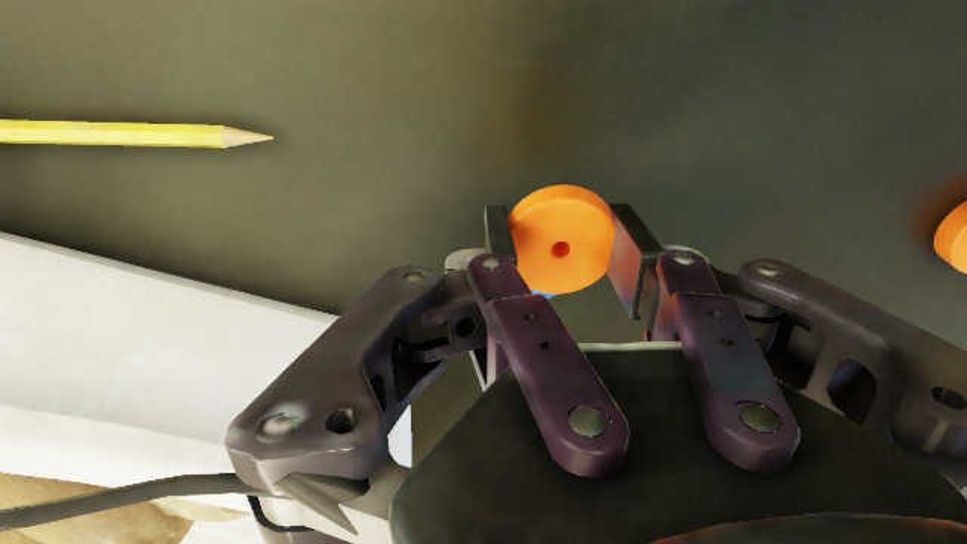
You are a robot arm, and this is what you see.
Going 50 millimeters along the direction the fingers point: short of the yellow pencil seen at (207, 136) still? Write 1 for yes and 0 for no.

0

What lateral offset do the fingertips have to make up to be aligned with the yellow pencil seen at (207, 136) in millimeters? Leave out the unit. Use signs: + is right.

-116

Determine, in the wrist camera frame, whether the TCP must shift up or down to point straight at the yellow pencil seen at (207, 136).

up

